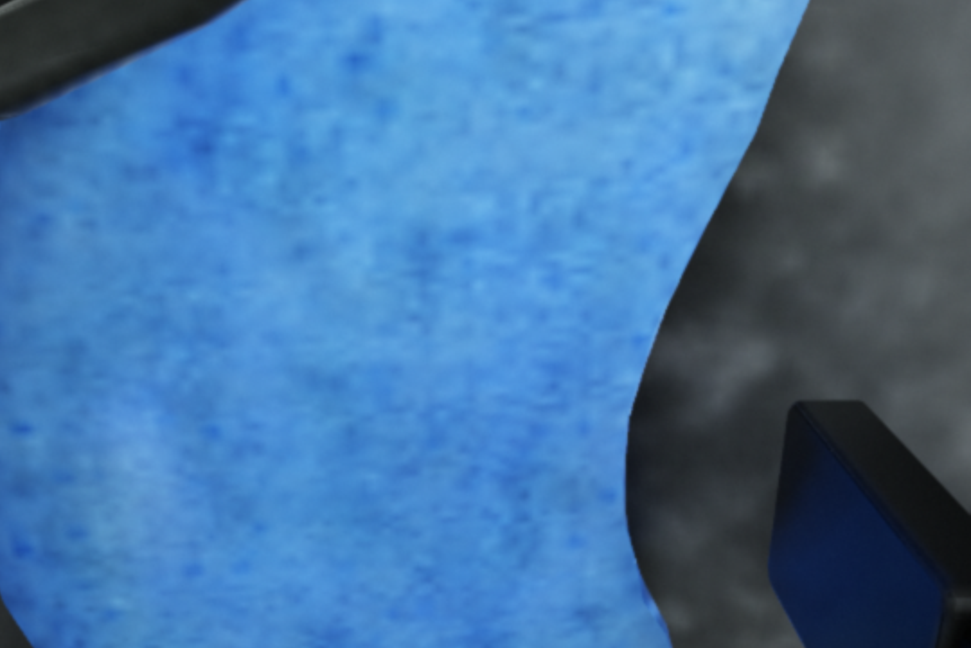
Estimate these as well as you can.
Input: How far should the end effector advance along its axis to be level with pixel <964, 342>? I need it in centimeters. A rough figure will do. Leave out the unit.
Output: 1
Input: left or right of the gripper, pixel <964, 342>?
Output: right
